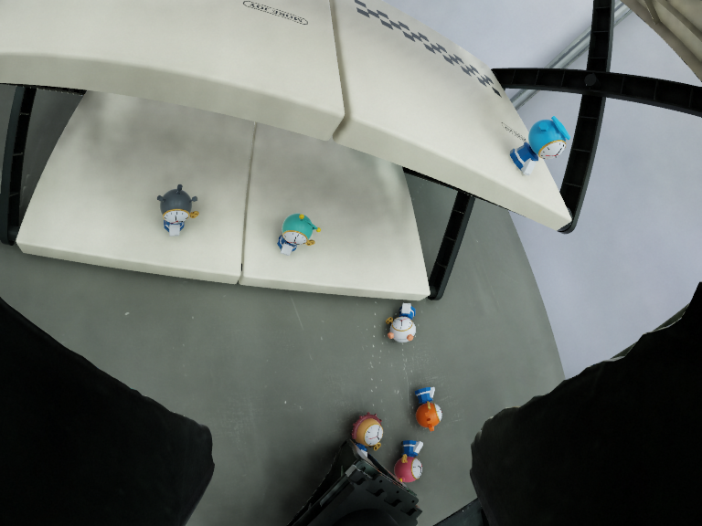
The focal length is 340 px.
Relative to the camera, the dark grey toy at (182, 205) sits at a depth of twenty-six centimetres.
Measured from the camera, the farther of the blue toy at (553, 131) and the teal toy at (292, 230) is the teal toy.
Relative to the camera, the pink toy at (409, 470) sits at a depth of thirty centimetres.
The blue toy at (553, 131) and the orange toy at (423, 415) are thirty-one centimetres apart.
The range from the camera to the orange toy at (423, 415) is thirty-four centimetres.
Relative to the camera, the spot at pixel (565, 228) sits at a depth of twenty-eight centimetres.
